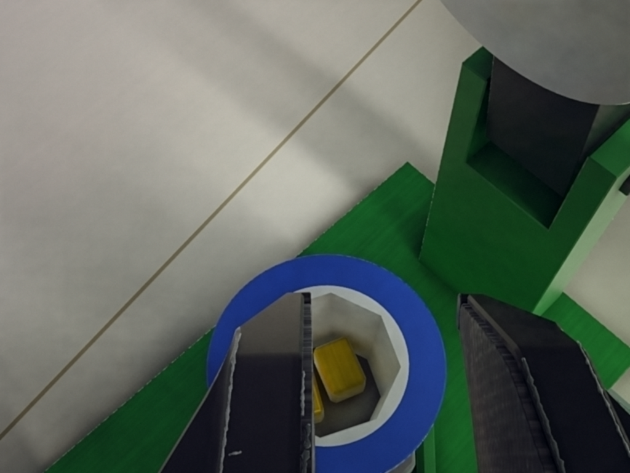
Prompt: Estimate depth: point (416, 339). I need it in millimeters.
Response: about 142 mm

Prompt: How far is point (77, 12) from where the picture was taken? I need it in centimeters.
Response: about 27.3 cm

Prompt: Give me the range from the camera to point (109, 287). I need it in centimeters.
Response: about 22.4 cm

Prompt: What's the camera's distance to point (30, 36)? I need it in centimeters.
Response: about 26.9 cm

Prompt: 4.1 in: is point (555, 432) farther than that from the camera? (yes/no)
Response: no

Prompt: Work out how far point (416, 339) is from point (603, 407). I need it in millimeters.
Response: about 72 mm

